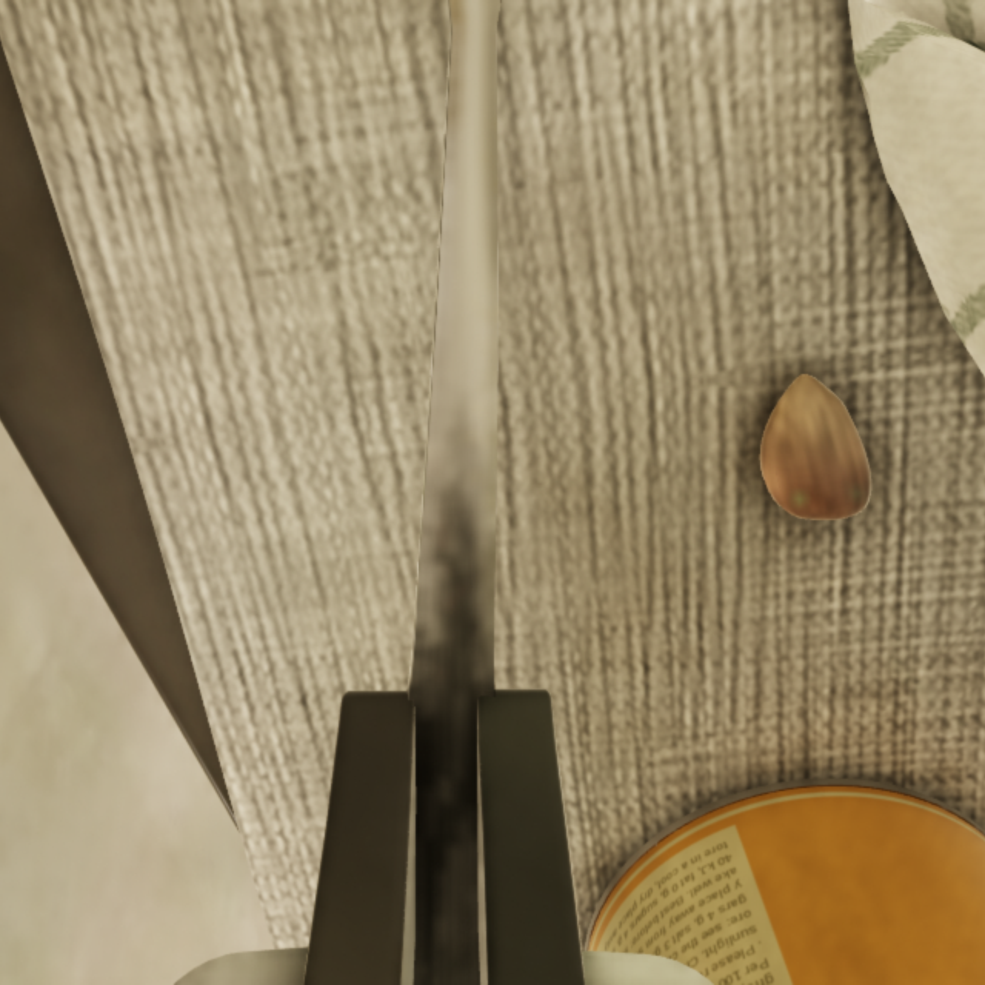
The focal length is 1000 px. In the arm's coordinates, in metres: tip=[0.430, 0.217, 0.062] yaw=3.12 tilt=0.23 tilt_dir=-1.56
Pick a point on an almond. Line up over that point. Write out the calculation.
Almond: at (799, 477)
Spot straight below the gripper: (455, 518)
Offset right in the image ≈ 0.051 m
Offset up in the image ≈ 0.010 m
Image right, in the arm's axes = (cos(yaw), sin(yaw)) = (cos(3.12), sin(3.12)) = (-1.000, 0.022)
Image up, in the arm's axes = (-sin(yaw), cos(yaw)) = (-0.022, -1.000)
Move = offset right * image right + offset up * image up = 0.051 * (-1.000, 0.022) + 0.010 * (-0.022, -1.000) = (-0.051, -0.009) m
Target = tip + move = (0.430, 0.217) + (-0.051, -0.009) = (0.379, 0.208) m
Length of the move = sqrt((-0.051)^2 + (-0.009)^2) = 0.052 m
Lined up before moving (within 0.02 m)? 0.052 >= 0.02, so no
